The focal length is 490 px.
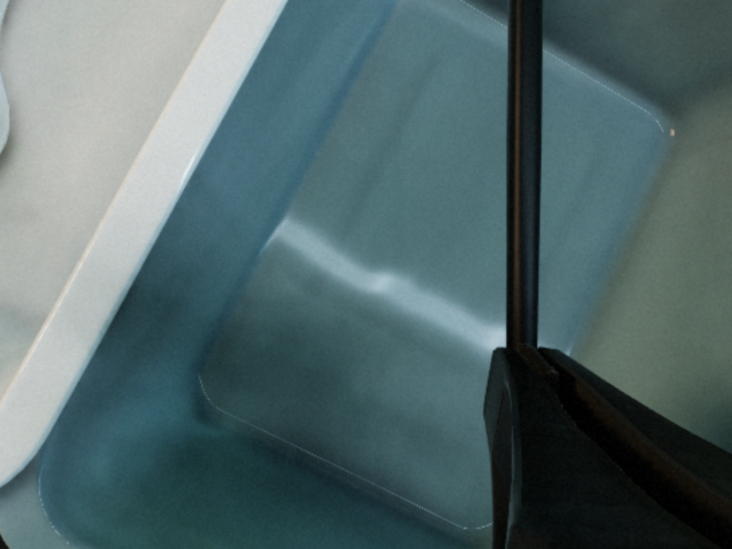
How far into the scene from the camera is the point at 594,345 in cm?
24.5

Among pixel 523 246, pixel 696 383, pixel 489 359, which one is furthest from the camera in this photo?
pixel 489 359

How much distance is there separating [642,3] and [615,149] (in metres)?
0.069

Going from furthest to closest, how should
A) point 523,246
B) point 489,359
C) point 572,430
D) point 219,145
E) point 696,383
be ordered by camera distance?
point 489,359 > point 696,383 > point 219,145 > point 523,246 > point 572,430

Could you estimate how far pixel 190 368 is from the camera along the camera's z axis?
0.209m

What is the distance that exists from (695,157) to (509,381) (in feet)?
0.702

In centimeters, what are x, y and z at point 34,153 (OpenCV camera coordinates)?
(-14.7, -5.4, 20.5)

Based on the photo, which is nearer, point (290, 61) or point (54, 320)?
point (54, 320)

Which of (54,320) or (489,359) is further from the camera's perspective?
(489,359)

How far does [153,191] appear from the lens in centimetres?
12.9

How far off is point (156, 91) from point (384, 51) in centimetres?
11.1

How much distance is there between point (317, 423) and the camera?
8.92 inches

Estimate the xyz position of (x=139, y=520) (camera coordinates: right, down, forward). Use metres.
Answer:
(-0.069, 0.074, 0.146)

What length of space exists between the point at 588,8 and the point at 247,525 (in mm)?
261

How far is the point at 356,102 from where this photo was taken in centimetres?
23.3

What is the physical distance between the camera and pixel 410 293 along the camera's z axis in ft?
0.776

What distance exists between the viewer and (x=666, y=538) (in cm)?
5.4

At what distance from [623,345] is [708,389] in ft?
0.135

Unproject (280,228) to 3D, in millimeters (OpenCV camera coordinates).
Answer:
(-41, -21, 225)

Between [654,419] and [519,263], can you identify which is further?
[519,263]

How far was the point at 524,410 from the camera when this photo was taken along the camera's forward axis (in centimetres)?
8.9

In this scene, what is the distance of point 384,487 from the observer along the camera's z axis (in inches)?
9.14

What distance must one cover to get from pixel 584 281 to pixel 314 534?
0.175 meters
